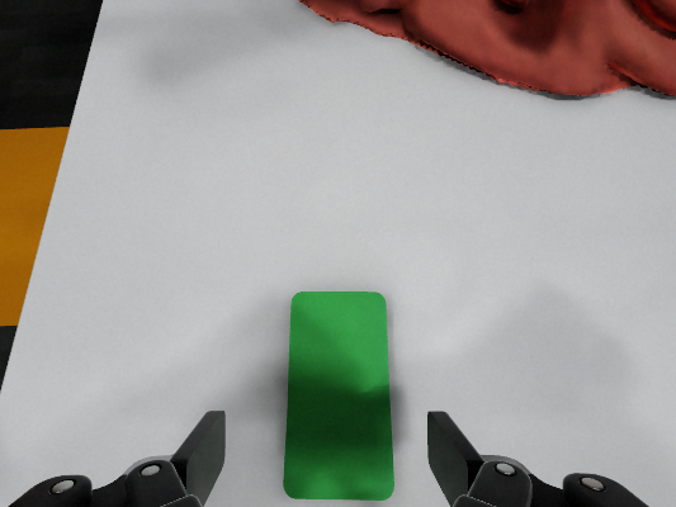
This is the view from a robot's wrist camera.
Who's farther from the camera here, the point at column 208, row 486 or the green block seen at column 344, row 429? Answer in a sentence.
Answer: My answer is the green block seen at column 344, row 429.
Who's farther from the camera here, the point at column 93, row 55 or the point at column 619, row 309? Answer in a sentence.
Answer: My answer is the point at column 93, row 55.
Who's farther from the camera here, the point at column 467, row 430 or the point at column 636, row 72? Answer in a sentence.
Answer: My answer is the point at column 636, row 72.
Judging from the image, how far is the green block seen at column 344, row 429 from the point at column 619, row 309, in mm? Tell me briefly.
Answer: Roughly 182 millimeters in a straight line.
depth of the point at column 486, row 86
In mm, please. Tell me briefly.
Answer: 259 millimeters, roughly.
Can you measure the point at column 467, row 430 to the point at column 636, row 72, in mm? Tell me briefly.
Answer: Estimated: 272 millimeters.
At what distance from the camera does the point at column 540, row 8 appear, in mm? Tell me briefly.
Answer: Close to 279 millimeters.
